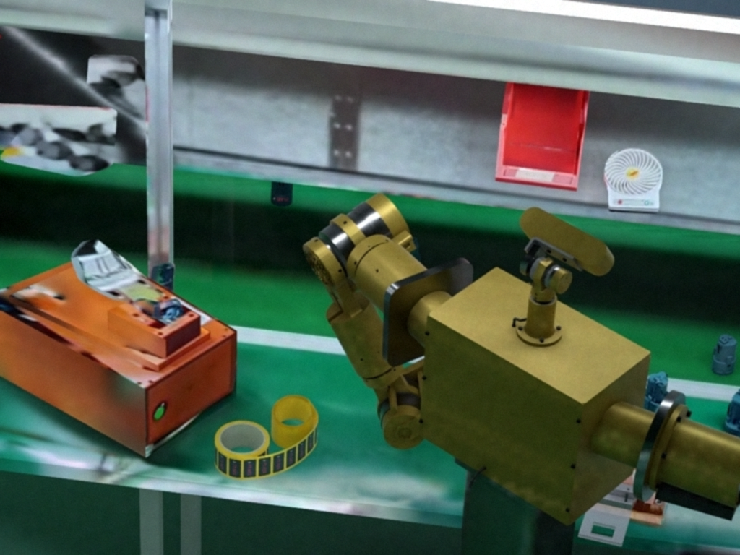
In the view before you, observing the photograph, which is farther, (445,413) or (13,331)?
(13,331)

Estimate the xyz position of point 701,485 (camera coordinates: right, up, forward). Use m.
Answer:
(0.496, -0.311, 3.633)

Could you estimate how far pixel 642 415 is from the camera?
144.85 inches

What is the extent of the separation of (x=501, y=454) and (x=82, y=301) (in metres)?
0.960

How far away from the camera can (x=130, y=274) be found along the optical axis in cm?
435.7

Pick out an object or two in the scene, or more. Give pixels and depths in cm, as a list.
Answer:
- blue housing [726,367]: 458.2 cm
- small white fan [642,186]: 433.2 cm
- yellow label roll [251,434]: 435.3 cm

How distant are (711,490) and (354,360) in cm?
75.9

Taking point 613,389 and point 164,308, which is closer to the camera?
point 613,389

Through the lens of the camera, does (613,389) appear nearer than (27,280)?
Yes

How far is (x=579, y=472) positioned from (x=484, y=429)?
0.178m

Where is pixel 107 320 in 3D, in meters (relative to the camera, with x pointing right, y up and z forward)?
(-0.470, -0.077, 4.343)

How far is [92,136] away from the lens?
441.3 centimetres

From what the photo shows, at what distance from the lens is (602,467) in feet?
12.349

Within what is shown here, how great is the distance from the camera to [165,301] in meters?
4.281

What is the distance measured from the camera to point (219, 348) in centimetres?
434.3

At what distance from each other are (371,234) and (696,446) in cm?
71.1

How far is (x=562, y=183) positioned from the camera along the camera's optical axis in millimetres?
4355

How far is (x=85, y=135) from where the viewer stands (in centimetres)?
441.4
